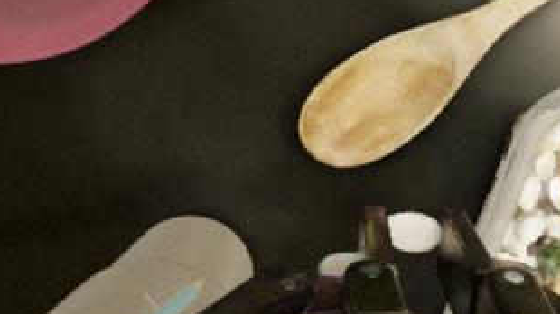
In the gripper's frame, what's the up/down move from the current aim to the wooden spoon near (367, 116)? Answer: 2.1 centimetres up.
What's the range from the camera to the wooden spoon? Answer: 23.6 centimetres.
